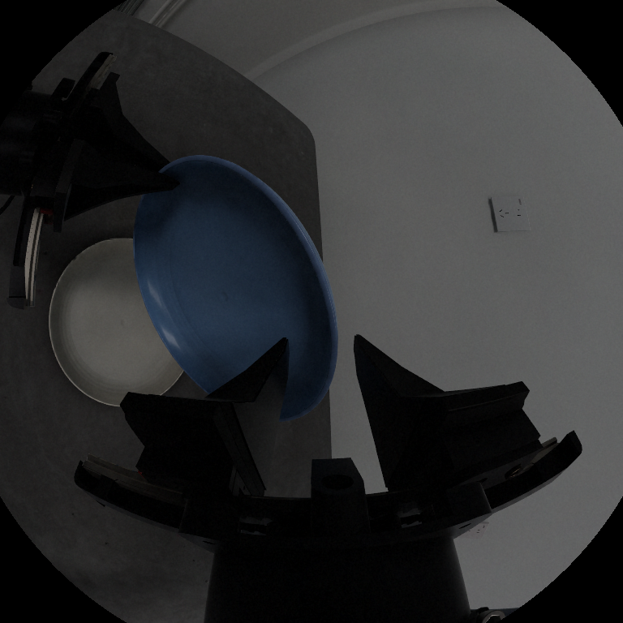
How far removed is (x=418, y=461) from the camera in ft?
0.19

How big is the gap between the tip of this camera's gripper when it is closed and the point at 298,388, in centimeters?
5.8

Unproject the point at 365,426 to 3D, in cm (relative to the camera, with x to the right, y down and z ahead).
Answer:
(15.1, 32.2, 63.9)

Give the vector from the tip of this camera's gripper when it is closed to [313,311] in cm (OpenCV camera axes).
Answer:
(-0.4, -1.8, 1.3)

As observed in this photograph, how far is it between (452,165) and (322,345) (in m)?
0.60

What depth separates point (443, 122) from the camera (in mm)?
459

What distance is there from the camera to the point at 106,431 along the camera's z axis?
21.0 centimetres

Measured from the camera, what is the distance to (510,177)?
0.40 m

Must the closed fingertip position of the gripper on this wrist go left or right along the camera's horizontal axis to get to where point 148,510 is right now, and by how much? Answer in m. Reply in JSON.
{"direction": "left", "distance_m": 0.052}

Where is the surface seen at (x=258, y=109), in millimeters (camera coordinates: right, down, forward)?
(-126, -478, 445)

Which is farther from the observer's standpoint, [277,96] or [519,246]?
[277,96]

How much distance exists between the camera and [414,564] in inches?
0.87

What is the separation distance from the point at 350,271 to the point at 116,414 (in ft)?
1.93

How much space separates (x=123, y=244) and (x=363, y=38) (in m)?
1.08

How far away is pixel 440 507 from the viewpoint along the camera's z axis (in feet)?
0.10

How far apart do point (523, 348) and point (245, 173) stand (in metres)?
0.62

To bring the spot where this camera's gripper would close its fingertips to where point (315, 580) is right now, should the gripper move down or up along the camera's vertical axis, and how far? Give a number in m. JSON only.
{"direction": "down", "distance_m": 0.020}

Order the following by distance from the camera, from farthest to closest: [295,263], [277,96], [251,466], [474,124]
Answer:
[277,96]
[474,124]
[295,263]
[251,466]

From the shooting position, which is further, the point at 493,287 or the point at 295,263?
the point at 493,287

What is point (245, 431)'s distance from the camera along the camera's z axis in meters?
0.06

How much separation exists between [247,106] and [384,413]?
0.62 m

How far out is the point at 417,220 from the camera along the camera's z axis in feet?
1.76

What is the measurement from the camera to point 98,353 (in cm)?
21.4

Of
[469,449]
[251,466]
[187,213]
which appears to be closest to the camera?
[469,449]

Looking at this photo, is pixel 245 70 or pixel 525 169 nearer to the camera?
pixel 525 169

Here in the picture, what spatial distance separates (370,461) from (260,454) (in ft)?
2.33

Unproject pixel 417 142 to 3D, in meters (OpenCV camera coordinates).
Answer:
(0.277, -0.442, 0.507)
